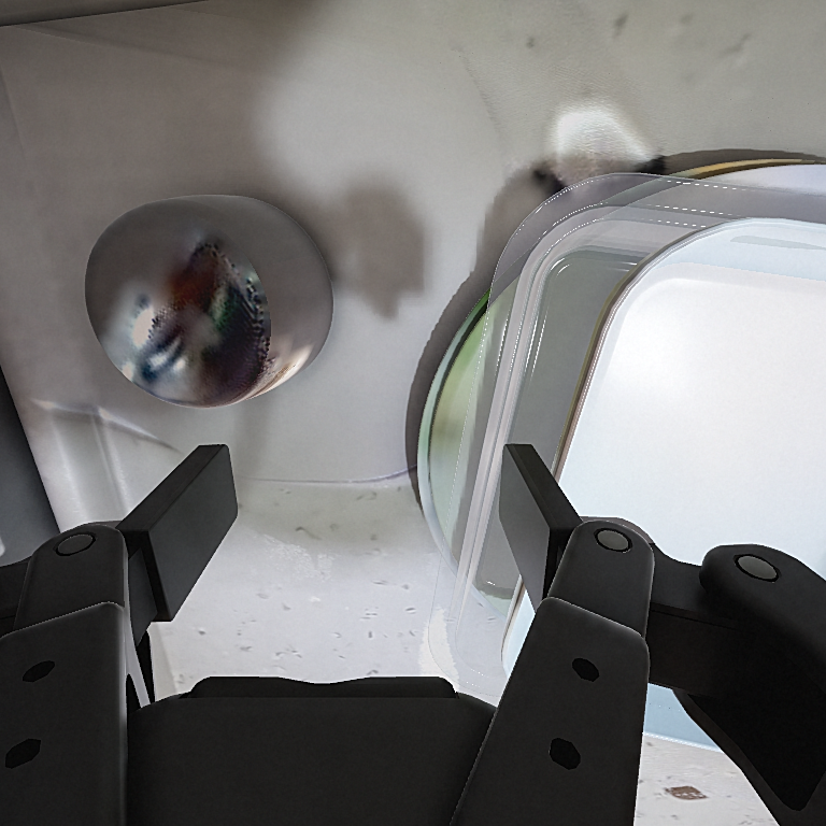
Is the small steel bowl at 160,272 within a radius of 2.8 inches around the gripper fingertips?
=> No.
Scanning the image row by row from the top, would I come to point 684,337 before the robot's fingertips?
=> Yes.
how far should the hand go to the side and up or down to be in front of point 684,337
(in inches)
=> 4.4 inches to the right; 1.0 inches up.
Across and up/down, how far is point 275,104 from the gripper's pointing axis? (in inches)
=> 1.8 inches to the left; 4.5 inches up.
